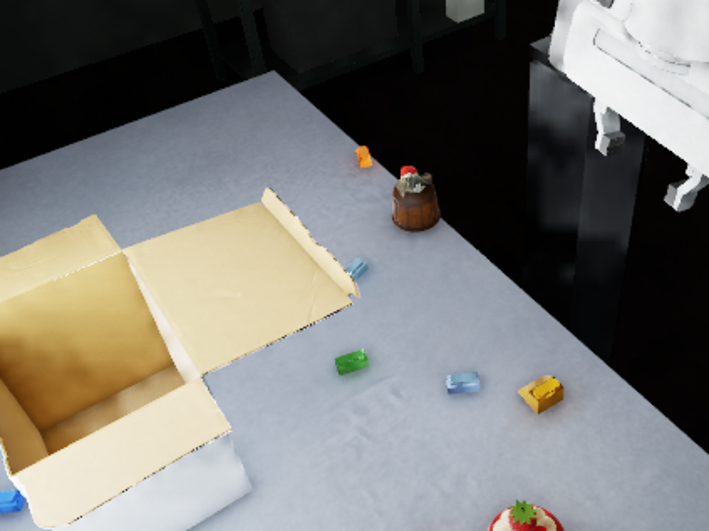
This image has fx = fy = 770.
The camera is separated from the orange toy brick at (548, 394) by 28 in.
The camera is separated from the chocolate cake at (411, 198) by 36 in.
The camera is separated from the point at (93, 166) by 44 in.
